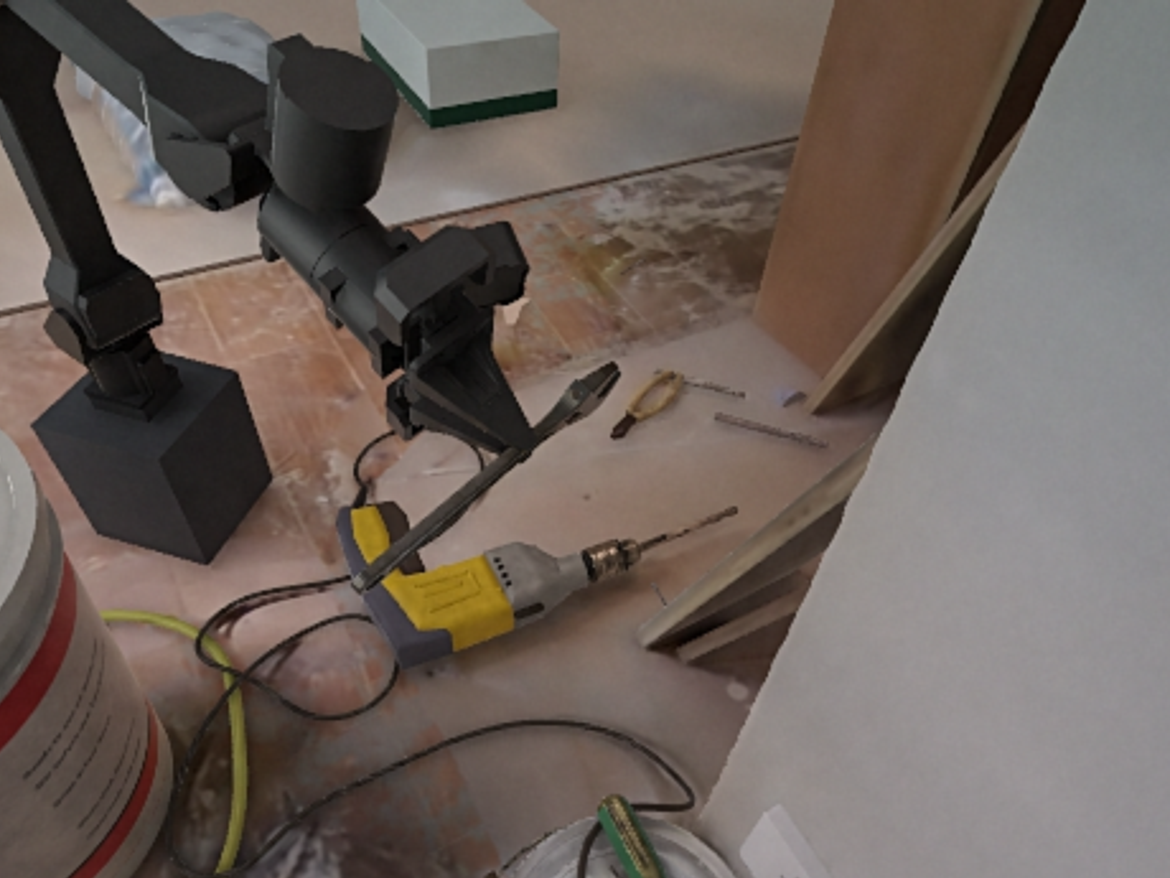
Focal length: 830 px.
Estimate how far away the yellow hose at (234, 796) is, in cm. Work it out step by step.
Actual size ~ 16.1 cm
Endpoints: (229, 869), (241, 700)
Size in pixels = sqrt((241 - 229)**2 + (869 - 700)**2) = 169 px
Depth = focal length * actual size / size in pixels = 830 * 16.1 / 169 = 79.1 cm
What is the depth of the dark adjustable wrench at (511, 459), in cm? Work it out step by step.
Actual size ~ 19.5 cm
Endpoints: (360, 595), (617, 366)
Size in pixels = sqrt((617 - 360)**2 + (595 - 366)**2) = 344 px
Depth = focal length * actual size / size in pixels = 830 * 19.5 / 344 = 47.0 cm
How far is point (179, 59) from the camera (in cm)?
48.7
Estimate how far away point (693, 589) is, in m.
0.769
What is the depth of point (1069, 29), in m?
0.864
